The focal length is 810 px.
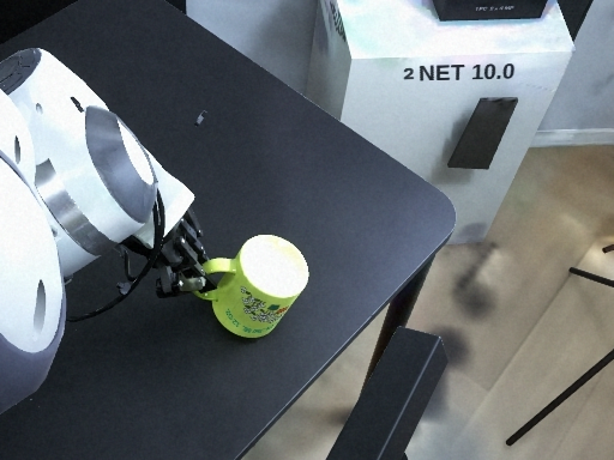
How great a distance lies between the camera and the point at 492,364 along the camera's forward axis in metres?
1.837

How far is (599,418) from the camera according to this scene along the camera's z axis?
178.6 cm

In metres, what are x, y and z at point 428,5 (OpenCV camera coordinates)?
(0.232, -0.429, 1.546)

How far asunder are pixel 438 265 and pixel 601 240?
44.7cm

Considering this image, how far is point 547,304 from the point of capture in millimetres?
1944

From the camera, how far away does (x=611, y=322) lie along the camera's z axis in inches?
76.07

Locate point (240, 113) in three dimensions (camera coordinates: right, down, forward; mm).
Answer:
(-97, -170, 1178)

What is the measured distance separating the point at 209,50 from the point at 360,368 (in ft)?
2.785

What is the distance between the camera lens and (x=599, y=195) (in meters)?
2.158

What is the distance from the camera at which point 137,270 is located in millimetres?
1010

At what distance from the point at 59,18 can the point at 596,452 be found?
1377 mm

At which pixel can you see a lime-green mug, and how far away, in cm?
[244, 284], 89.1 cm

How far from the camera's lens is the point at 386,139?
64.66 inches

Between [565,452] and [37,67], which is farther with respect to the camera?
[565,452]

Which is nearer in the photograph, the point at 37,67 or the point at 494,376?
the point at 37,67

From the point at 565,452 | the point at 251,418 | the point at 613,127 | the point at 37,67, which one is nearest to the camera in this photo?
the point at 37,67

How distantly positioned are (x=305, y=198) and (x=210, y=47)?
31.9cm

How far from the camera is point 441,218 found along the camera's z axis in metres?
1.102
